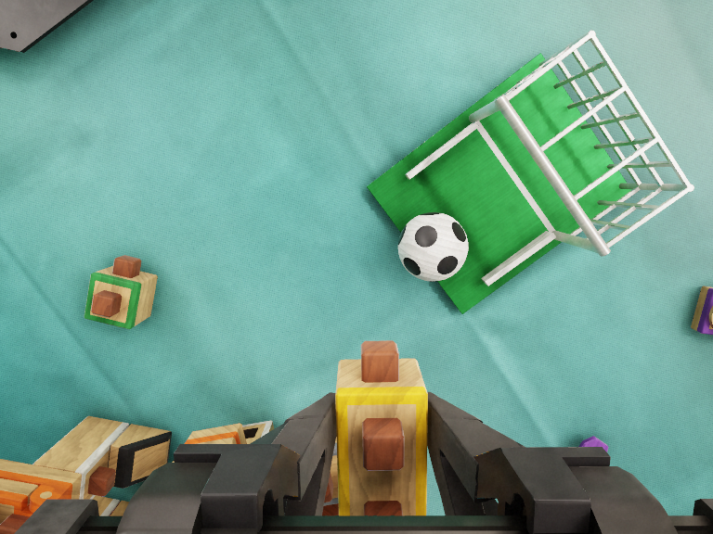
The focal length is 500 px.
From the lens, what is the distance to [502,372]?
0.360 metres

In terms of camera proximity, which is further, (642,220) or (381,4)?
(381,4)

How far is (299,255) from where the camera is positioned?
34.6cm

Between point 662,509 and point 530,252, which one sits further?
point 530,252

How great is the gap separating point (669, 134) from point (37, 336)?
46.0 centimetres

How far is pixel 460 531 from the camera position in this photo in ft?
0.338

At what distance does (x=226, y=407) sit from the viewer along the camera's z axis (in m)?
0.367

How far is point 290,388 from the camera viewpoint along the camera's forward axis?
0.364m

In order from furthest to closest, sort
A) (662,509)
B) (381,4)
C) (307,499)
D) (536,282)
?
(536,282) → (381,4) → (307,499) → (662,509)

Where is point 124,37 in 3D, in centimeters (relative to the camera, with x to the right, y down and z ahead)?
(-15.0, -14.9, 32.2)

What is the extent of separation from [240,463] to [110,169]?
0.963ft

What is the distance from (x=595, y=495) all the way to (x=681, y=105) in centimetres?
32.0

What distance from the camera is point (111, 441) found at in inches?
13.54

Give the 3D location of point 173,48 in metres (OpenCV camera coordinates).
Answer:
(-0.119, -0.142, 0.323)

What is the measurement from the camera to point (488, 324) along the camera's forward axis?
1.160 ft

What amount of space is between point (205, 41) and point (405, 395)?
0.270 m

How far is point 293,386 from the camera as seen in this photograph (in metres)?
0.364
